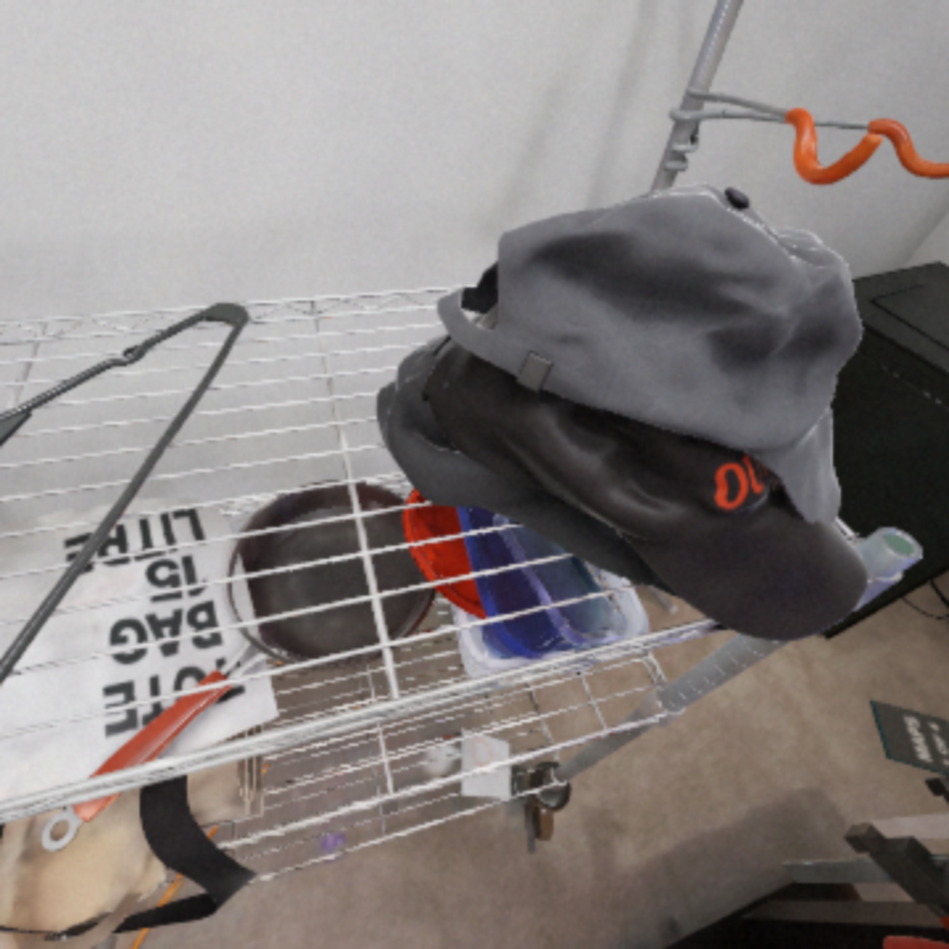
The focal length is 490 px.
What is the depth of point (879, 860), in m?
0.415
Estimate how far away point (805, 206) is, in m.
1.124
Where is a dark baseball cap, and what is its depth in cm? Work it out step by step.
Position in the image: (615, 473)
Edges: (450, 350), (848, 616)
Apparent size = sqrt((848 - 450)^2 + (616 - 350)^2) = 479 px
Real size ≈ 28.3 cm
Distance = focal length * real size / apparent size = 490 * 28.3 / 479 = 28.9 cm
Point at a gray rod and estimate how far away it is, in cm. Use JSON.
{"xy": [668, 164], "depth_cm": 69.0}
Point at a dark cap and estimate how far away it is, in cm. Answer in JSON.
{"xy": [402, 438], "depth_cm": 33.9}
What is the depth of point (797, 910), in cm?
81.0
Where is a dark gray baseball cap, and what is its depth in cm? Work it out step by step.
Position in the image: (715, 336)
Edges: (632, 418), (741, 192)
Apparent size = sqrt((741 - 632)^2 + (418 - 192)^2) = 251 px
Real size ≈ 11.6 cm
Distance = focal length * real size / apparent size = 490 * 11.6 / 251 = 22.6 cm
